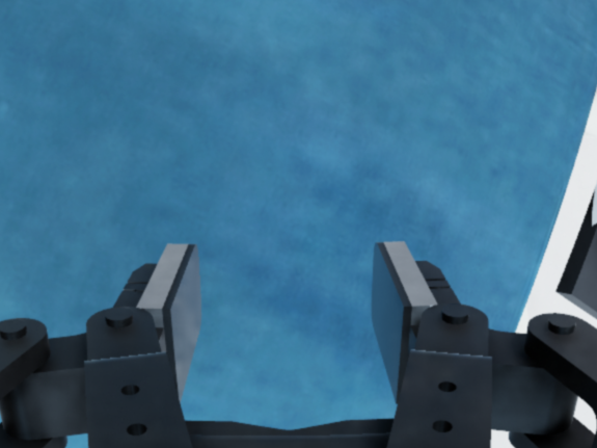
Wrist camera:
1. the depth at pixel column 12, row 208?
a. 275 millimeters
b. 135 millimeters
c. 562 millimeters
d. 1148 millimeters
a
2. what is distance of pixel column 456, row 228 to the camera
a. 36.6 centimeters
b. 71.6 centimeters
a
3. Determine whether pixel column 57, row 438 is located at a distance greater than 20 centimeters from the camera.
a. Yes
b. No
b
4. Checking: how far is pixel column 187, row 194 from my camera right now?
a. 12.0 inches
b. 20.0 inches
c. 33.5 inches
a
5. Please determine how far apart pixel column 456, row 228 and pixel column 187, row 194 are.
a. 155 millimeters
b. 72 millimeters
a
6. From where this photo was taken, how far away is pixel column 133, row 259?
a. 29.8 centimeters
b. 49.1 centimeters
a
